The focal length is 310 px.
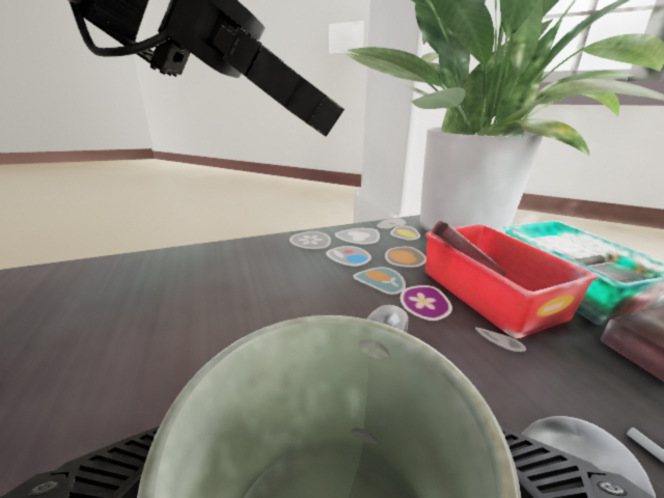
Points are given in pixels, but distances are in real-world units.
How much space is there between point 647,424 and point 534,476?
0.738 ft

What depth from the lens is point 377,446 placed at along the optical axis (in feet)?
0.505

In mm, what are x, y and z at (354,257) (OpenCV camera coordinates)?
(32, 12, 440)

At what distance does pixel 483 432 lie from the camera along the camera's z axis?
88 mm

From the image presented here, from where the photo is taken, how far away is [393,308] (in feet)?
0.499

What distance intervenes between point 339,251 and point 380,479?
32.5 centimetres

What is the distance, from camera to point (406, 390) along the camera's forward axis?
0.416 feet

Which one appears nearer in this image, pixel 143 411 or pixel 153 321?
pixel 143 411

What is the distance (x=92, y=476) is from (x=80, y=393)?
21.0 cm

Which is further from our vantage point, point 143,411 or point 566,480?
point 143,411

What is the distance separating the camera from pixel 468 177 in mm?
437

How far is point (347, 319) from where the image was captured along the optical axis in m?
0.128

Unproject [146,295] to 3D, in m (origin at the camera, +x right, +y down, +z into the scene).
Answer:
(-0.213, 0.053, 0.358)

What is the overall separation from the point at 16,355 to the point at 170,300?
128mm

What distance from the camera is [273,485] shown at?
0.149m

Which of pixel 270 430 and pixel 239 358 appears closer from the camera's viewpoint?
pixel 239 358

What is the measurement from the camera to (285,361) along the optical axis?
0.131 meters
